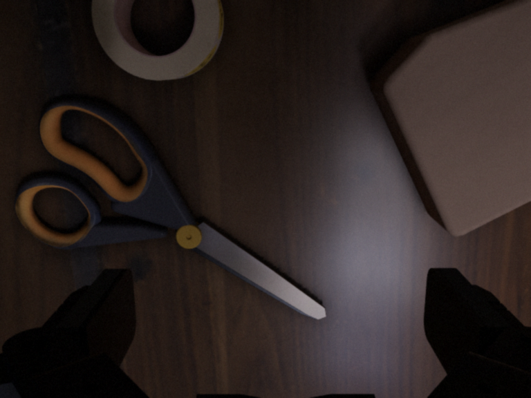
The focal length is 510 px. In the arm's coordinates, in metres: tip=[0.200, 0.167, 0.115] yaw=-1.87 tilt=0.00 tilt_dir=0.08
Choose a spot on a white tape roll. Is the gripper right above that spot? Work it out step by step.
White tape roll: pixel (207, 17)
Where the gripper would land: (274, 183)
Error right in the image ~ -0.033 m
Error up in the image ~ 0.090 m
Image right, in the arm's axes = (cos(yaw), sin(yaw)) = (cos(-1.87), sin(-1.87)) = (-0.295, -0.956)
Image up, in the arm's axes = (-sin(yaw), cos(yaw)) = (0.956, -0.295)
Move = error right * image right + error up * image up = -0.033 * (-0.295, -0.956) + 0.090 * (0.956, -0.295) = (0.096, 0.005) m
Target = tip + move = (0.200, 0.167) + (0.096, 0.005) = (0.296, 0.172) m
Length of the move = sqrt(0.096**2 + 0.005**2) = 0.096 m
Lined up (within 0.02 m)? 0.096 >= 0.02, so no
